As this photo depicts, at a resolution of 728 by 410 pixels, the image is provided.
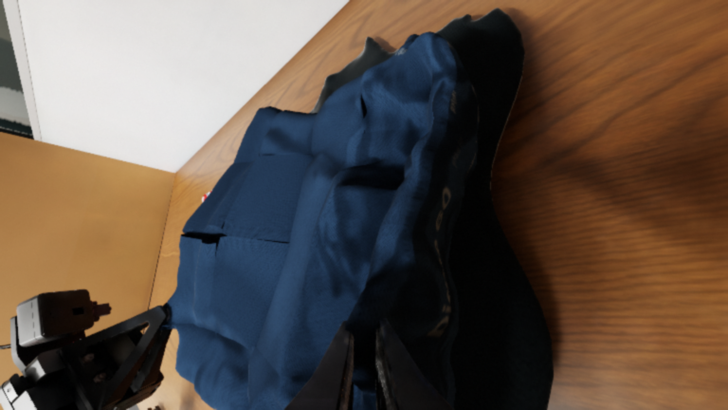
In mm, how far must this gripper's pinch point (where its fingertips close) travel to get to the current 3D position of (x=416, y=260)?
35

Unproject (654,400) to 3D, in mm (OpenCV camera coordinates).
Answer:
(154, 103, 141)

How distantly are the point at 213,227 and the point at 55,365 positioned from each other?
16.8 centimetres

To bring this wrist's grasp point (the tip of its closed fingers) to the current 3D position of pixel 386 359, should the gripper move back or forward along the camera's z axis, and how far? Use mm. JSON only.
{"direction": "back", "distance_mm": 28}

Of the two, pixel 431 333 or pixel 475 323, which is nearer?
pixel 431 333

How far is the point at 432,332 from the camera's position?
0.111 metres

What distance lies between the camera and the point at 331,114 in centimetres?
21.7

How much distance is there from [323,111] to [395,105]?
0.239 ft

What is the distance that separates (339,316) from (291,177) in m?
0.130

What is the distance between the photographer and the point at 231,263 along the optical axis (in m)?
0.220

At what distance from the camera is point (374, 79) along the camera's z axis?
18.5 cm

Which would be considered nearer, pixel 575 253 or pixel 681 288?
pixel 681 288

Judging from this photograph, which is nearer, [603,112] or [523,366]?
[523,366]

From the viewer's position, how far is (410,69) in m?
0.164

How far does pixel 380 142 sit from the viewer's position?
0.183m

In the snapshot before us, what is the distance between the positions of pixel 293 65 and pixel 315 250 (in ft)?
1.626

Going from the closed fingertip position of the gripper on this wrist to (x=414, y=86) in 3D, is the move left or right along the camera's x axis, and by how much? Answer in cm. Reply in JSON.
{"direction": "right", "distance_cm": 3.2}

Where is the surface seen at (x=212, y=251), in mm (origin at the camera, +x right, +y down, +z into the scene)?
(-127, 39, 224)

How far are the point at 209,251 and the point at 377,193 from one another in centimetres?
16.3

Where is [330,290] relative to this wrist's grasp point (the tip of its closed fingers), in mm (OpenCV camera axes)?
(-20, 4, 60)

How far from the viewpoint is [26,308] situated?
0.787 feet

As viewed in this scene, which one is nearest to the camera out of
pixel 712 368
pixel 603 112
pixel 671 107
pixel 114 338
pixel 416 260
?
pixel 416 260

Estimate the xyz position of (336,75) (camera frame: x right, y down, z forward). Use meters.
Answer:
(-0.039, -0.179, 0.368)

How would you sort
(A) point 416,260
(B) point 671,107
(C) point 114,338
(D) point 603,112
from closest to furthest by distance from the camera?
1. (A) point 416,260
2. (B) point 671,107
3. (D) point 603,112
4. (C) point 114,338

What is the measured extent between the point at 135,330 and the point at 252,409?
0.629 feet

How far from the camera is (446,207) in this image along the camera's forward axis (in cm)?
13.2

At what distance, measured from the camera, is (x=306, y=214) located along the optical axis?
0.194 m
